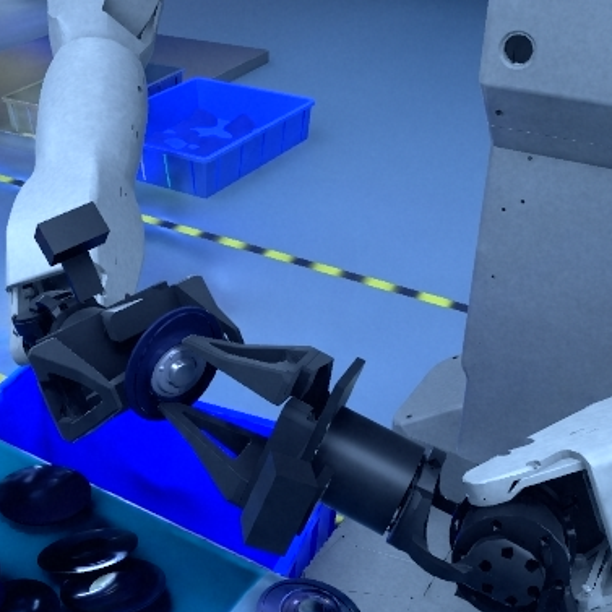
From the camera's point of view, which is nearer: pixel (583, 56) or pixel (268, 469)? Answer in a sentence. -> It's pixel (268, 469).
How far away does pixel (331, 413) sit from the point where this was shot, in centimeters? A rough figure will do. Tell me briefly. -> 49 cm from the camera.
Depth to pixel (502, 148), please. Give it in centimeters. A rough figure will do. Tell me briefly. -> 88 cm, roughly.
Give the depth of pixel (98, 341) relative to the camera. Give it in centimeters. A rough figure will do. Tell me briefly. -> Depth: 60 cm.
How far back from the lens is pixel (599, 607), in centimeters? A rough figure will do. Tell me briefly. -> Somewhere near 51 cm.
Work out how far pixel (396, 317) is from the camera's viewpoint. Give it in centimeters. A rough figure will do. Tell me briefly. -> 229 cm from the camera.
